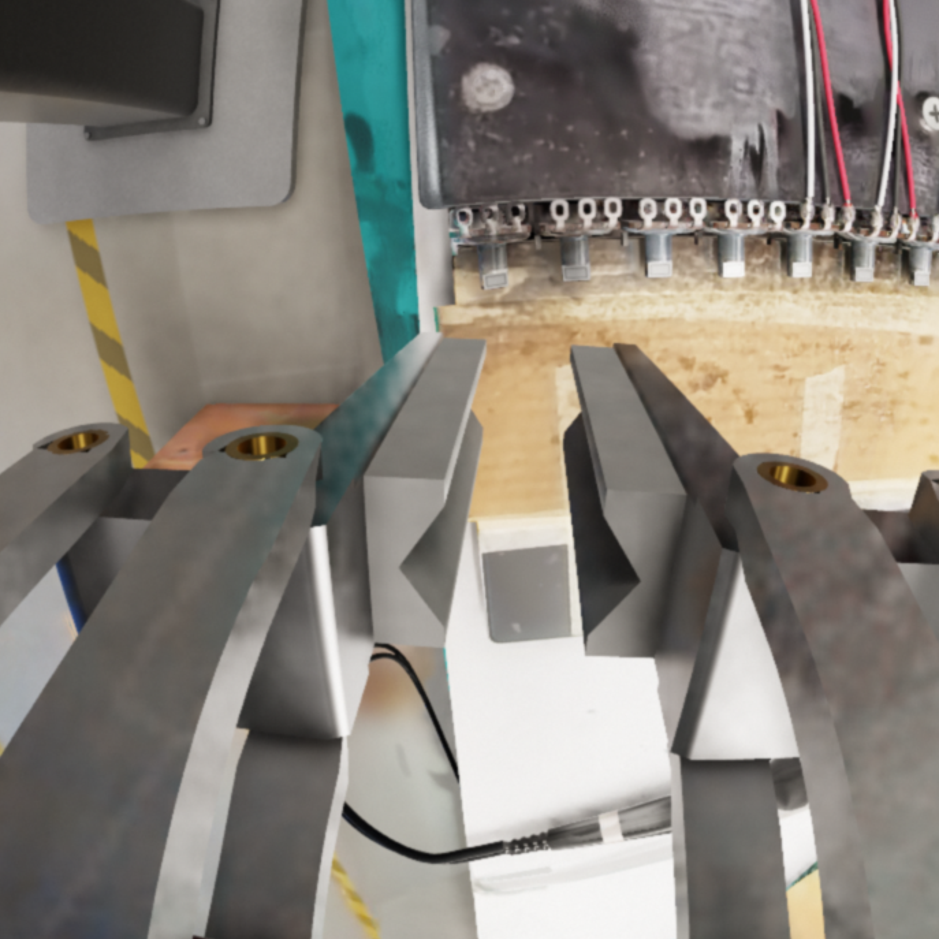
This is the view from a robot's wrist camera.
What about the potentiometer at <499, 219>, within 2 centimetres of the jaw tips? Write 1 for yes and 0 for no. 0
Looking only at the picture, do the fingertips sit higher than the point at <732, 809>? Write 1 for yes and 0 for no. 1.
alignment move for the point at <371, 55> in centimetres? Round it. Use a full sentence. The end effector points straight at the point at <371, 55> after shifting 3 centimetres to the left and 7 centimetres up.
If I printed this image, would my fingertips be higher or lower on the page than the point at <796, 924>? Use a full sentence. In the image, the fingertips appear higher than the point at <796, 924>.
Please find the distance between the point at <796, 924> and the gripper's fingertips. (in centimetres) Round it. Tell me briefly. The point at <796, 924> sits 30 centimetres from the gripper's fingertips.
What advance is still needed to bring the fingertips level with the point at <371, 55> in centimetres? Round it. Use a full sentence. Looking down the gripper's axis, the fingertips are behind the point at <371, 55> by 4 centimetres.
